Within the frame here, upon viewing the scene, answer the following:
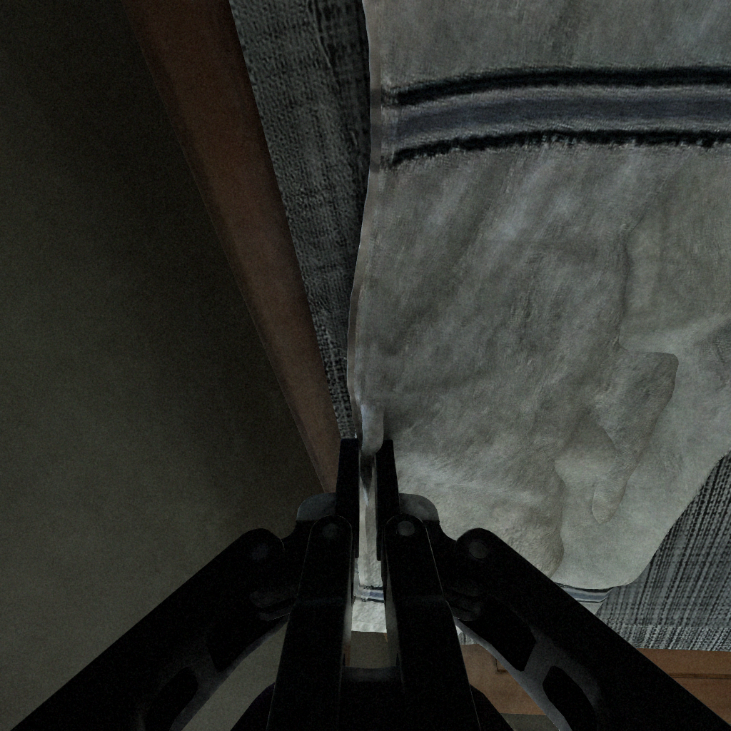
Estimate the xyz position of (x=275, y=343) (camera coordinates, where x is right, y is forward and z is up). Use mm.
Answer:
(-40, 157, 10)

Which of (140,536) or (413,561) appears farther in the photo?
(140,536)

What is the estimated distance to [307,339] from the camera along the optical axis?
15.4 cm

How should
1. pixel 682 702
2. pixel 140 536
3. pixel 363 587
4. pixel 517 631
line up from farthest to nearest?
1. pixel 363 587
2. pixel 140 536
3. pixel 517 631
4. pixel 682 702

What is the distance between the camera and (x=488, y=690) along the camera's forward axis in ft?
0.961

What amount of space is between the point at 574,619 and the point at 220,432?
224 mm

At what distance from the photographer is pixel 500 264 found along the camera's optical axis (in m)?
0.119

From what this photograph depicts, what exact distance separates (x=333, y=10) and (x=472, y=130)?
0.053m

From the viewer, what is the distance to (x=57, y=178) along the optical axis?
158 millimetres

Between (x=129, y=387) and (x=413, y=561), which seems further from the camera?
(x=129, y=387)

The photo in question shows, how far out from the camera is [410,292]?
11.8 cm

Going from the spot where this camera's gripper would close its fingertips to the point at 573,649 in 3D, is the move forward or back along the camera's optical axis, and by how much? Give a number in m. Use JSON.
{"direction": "back", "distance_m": 0.071}

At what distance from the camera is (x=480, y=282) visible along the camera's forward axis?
0.401 ft

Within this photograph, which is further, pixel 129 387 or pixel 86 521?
pixel 129 387

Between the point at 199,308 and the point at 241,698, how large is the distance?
0.845 feet

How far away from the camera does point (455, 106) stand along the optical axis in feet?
0.312

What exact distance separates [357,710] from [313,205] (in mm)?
134

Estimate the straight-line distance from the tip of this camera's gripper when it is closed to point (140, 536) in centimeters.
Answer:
12.5

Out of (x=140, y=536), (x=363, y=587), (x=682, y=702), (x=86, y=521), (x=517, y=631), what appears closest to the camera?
(x=682, y=702)

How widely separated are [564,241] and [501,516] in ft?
0.428

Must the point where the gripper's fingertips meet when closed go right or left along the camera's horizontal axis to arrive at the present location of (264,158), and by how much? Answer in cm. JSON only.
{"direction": "left", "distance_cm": 3.6}

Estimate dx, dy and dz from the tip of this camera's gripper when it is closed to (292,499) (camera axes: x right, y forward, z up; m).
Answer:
(-0.071, 0.195, -0.091)

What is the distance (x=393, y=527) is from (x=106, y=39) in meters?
0.292

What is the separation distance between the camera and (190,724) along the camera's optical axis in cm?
18.5

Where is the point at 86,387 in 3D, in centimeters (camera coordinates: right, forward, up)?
(-12.5, 15.7, -1.0)

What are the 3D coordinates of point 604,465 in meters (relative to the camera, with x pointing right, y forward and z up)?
(0.108, 0.158, -0.045)

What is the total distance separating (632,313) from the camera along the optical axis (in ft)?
0.407
